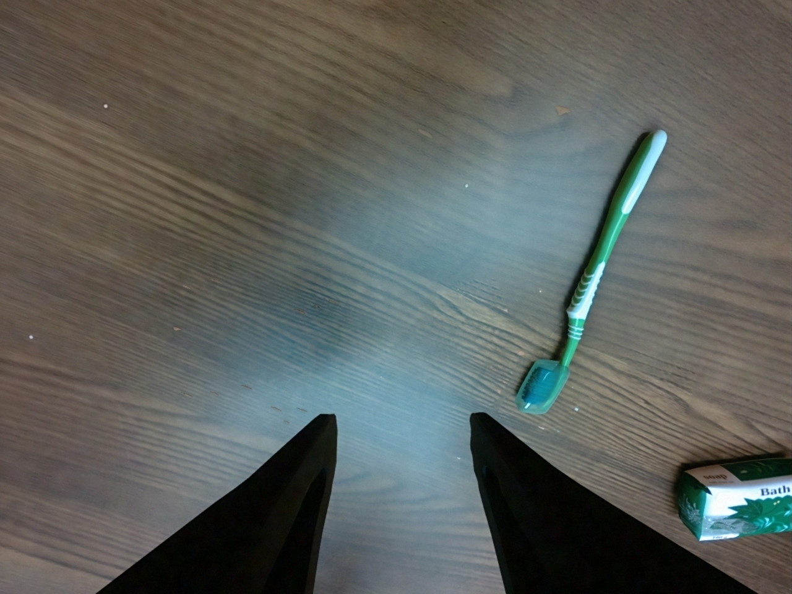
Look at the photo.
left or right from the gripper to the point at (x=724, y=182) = right
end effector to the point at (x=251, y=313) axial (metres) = 0.114
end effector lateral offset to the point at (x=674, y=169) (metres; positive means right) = 0.170
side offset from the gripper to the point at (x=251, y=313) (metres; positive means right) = -0.097
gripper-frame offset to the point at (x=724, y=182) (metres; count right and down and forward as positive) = (0.203, -0.072, 0.125)
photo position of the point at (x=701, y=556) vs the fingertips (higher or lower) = lower
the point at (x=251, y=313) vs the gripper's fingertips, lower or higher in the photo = higher
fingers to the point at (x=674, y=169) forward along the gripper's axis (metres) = 0.125
